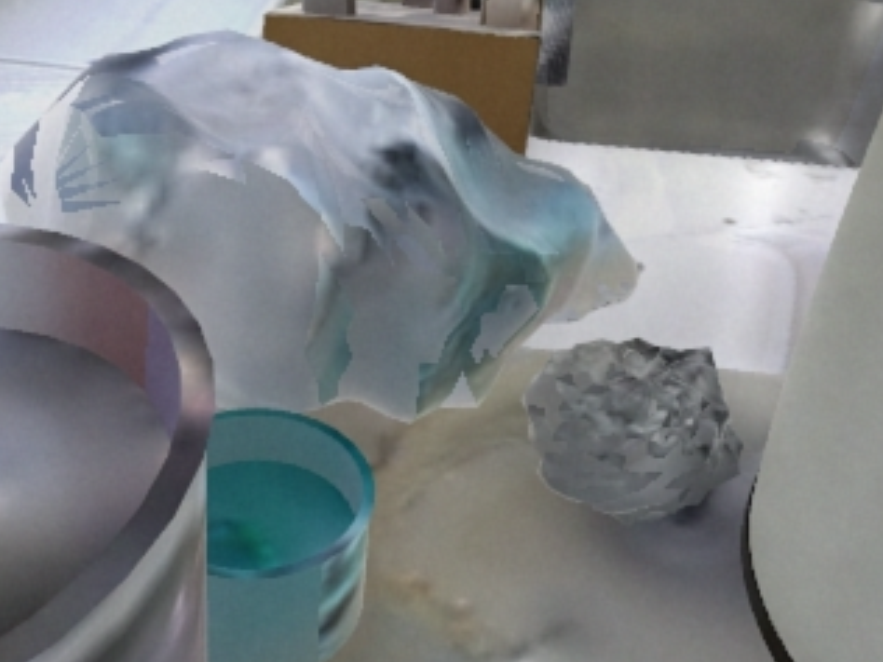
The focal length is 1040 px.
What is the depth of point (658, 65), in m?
1.089
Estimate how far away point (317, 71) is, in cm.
18.7
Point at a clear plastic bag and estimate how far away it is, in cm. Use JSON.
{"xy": [213, 182], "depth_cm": 16.6}
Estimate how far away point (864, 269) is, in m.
0.165
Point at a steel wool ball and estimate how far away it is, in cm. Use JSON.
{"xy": [590, 417], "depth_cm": 21.9}
